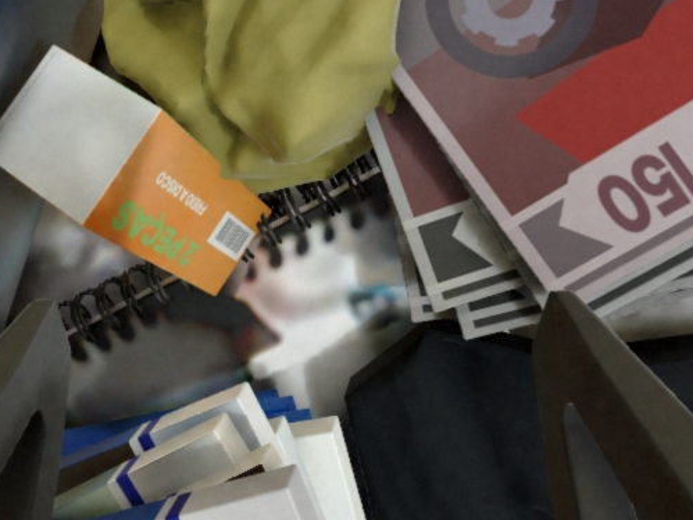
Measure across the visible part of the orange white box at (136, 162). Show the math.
Real size ≈ 4.2 cm
Edges: (91, 230), (168, 115)
Size in pixels = √((168 - 91)² + (230 - 115)²) = 138 px
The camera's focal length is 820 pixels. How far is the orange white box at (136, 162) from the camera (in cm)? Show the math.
Distance from the camera = focal length · real size / size in pixels = 820 · 4.2 / 138 = 25.0 cm
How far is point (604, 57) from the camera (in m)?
0.240
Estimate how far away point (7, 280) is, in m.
0.371
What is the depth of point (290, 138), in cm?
23.6
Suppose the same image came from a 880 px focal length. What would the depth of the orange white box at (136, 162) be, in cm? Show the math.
Distance from the camera = focal length · real size / size in pixels = 880 · 4.2 / 138 = 26.8 cm
